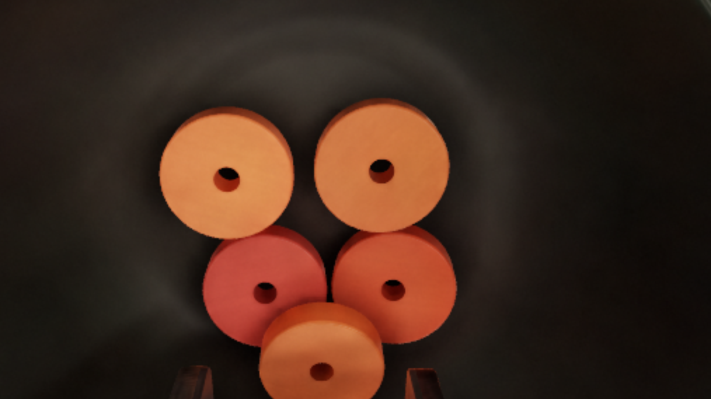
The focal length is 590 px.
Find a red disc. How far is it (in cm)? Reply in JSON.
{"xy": [431, 273], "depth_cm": 16.7}
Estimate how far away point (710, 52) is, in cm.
9.9
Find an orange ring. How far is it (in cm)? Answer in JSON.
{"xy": [314, 346], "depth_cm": 16.5}
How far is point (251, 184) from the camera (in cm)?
16.0
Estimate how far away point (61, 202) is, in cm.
15.6
